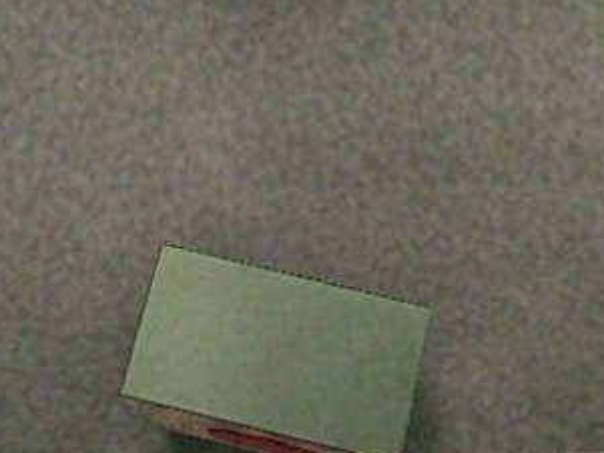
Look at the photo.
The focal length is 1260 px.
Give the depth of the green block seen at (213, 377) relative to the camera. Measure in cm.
~15.7 cm
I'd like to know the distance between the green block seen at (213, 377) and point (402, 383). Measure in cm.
~2.4 cm
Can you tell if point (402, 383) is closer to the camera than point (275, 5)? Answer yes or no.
yes
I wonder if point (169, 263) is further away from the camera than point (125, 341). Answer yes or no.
no
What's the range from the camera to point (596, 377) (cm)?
~19.3 cm
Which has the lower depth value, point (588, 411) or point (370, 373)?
point (370, 373)
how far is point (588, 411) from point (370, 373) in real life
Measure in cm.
~5.1 cm
